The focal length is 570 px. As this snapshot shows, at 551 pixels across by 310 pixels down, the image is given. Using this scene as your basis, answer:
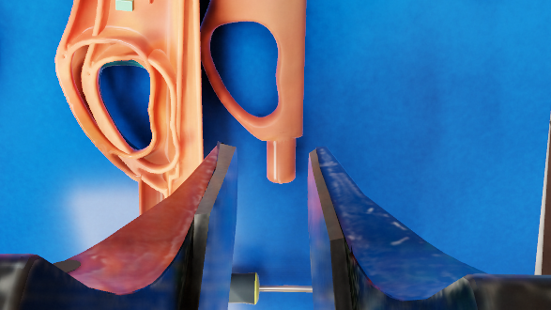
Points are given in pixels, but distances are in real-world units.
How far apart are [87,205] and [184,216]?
165mm

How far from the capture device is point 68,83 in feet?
0.598

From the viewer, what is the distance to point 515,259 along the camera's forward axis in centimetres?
25.6

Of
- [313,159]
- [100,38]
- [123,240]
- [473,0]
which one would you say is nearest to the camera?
[123,240]

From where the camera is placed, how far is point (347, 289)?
85mm

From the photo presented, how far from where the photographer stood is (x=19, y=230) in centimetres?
25.6

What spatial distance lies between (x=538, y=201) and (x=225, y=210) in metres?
0.173

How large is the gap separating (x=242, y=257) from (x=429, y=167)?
0.092 metres

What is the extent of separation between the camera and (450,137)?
8.99 inches

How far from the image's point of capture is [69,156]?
23.7 centimetres

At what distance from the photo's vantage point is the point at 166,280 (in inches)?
2.93

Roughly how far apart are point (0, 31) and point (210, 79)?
0.261ft

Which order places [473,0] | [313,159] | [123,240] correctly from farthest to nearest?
[473,0] > [313,159] > [123,240]

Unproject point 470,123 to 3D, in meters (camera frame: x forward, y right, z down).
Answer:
(0.225, 0.077, -0.012)

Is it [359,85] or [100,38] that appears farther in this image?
[359,85]

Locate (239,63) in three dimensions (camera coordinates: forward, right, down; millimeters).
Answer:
(216, -13, -35)

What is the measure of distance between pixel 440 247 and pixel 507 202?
35 mm

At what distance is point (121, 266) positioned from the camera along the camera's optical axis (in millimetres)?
75

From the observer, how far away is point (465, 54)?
212 millimetres

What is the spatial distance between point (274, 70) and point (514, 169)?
0.353 ft

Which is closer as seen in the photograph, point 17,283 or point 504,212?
point 17,283

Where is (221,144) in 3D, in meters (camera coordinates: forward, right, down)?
(0.143, -0.014, -0.003)

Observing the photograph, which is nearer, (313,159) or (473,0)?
(313,159)
